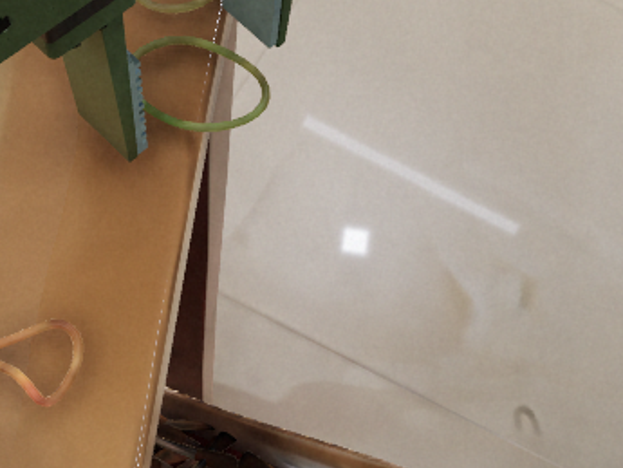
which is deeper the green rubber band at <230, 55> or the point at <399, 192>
The point at <399, 192> is more distant.
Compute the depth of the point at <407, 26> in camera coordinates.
It's 1.29 m away.
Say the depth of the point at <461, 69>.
1.27 m from the camera.
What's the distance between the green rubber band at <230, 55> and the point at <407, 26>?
About 0.99 m, straight-line.
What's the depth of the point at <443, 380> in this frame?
Its depth is about 1.08 m.
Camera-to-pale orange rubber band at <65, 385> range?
Roughly 0.28 m.
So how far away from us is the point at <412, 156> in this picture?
Its depth is about 1.20 m.
